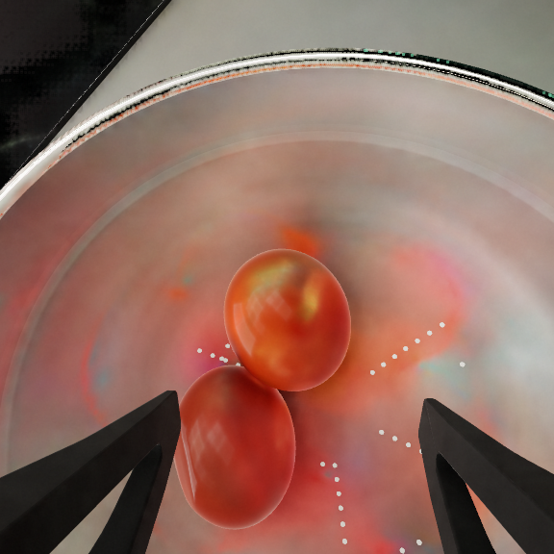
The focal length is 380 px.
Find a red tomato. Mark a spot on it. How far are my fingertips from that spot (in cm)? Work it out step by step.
Where the fingertips would meet: pixel (299, 411), depth: about 11.2 cm
Red tomato: pixel (304, 345), depth: about 14.5 cm
Forward = object depth - fingertip depth = 14.5 - 11.2 = 3.3 cm
Right of the fingertips: about 0.2 cm
Down from the fingertips: about -1.3 cm
Total distance = sqrt(forward^2 + right^2 + down^2) = sqrt(3.3^2 + 0.2^2 + (-1.3)^2) = 3.6 cm
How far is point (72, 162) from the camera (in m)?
0.110
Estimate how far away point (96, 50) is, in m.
0.256
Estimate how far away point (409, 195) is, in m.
0.154
